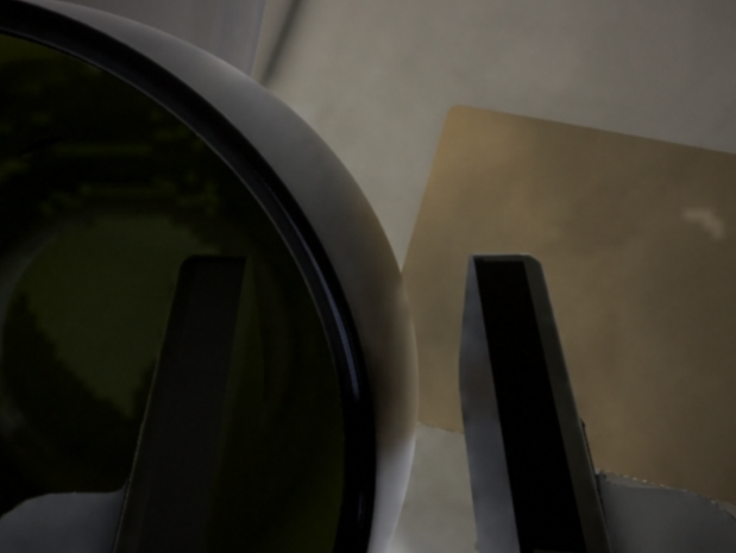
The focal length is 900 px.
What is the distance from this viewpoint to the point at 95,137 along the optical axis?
0.172 m

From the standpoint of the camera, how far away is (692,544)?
70mm

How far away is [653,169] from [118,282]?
0.665 feet

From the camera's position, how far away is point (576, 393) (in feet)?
0.927

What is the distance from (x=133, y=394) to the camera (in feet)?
0.604

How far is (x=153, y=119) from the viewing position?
0.550ft

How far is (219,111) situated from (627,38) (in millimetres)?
291

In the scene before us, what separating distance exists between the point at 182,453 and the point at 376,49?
294 millimetres

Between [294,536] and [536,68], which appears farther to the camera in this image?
[536,68]

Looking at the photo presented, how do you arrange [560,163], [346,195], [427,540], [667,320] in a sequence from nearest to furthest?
1. [346,195]
2. [427,540]
3. [667,320]
4. [560,163]

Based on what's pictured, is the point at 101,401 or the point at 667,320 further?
the point at 667,320

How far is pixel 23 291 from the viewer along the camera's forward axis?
182 millimetres

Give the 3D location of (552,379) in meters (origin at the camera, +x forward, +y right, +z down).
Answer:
(0.079, 0.016, 0.009)

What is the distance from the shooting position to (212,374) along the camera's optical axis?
3.10 inches

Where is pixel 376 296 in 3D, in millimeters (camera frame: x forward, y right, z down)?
(96, 1, 2)

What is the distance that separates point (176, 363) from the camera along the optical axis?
8.0cm

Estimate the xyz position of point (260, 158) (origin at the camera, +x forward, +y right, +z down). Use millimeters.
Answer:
(80, -10, -11)

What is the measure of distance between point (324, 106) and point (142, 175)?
0.167 m

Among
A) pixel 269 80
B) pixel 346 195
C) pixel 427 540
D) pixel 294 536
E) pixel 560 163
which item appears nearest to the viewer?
pixel 346 195

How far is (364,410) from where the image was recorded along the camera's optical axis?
0.267ft

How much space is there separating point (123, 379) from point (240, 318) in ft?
0.348

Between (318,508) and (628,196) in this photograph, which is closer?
(318,508)

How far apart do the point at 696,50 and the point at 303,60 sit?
148 millimetres
